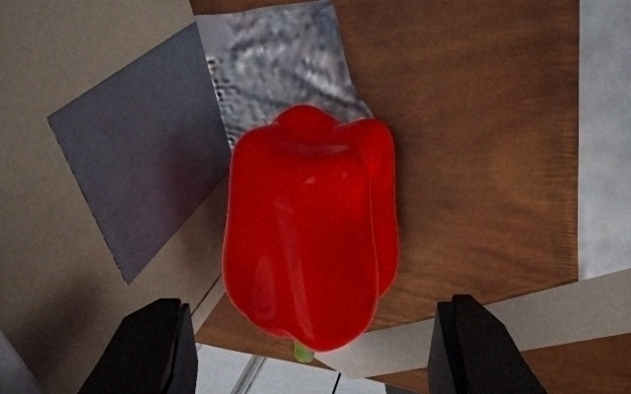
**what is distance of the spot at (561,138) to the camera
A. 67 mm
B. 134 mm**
B

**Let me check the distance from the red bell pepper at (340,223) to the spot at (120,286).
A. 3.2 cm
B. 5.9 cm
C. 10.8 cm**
B

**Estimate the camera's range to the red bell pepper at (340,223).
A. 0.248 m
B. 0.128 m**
B

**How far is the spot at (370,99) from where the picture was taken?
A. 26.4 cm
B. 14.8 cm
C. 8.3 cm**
B

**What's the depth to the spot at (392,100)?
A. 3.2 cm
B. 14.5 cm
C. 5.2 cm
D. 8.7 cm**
B

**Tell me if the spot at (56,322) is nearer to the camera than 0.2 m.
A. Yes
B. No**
A

